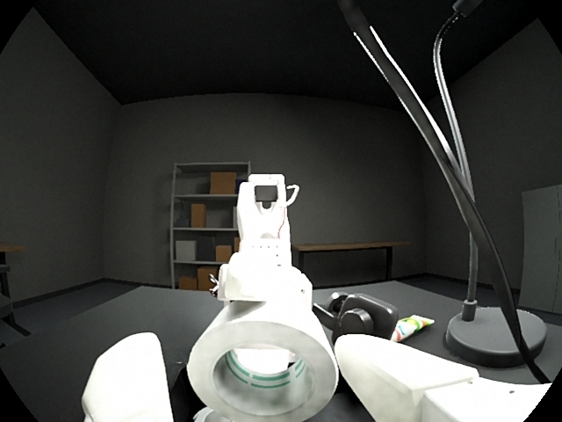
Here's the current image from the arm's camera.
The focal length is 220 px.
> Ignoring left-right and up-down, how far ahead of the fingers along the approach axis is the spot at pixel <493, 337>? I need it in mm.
90mm.
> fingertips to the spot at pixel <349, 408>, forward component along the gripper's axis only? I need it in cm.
8cm.
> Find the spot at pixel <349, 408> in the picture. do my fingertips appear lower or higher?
Higher.
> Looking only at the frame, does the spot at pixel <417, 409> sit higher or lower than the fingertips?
Lower.
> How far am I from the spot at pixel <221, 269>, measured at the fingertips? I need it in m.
0.06m.
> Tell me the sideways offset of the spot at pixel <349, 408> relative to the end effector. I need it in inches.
2in right.
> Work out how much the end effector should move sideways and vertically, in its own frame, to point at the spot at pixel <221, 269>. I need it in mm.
34mm left, 22mm up.
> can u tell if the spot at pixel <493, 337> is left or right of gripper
Right.
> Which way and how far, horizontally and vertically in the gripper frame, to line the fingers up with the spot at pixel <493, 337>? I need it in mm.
250mm right, 94mm down.
